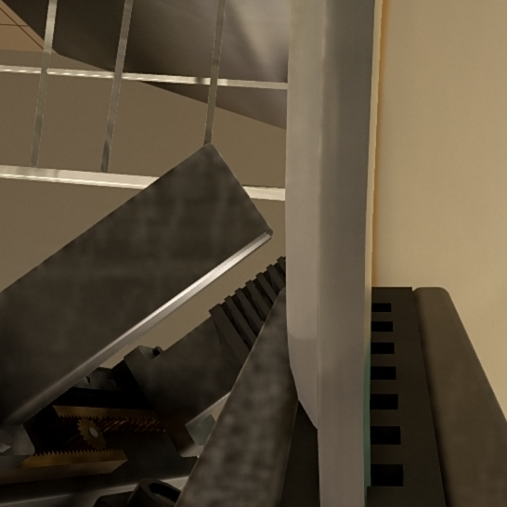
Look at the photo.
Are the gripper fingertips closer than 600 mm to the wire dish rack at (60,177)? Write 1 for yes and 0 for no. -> 1
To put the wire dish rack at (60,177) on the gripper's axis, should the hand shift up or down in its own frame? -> down
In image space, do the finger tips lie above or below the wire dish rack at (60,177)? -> below
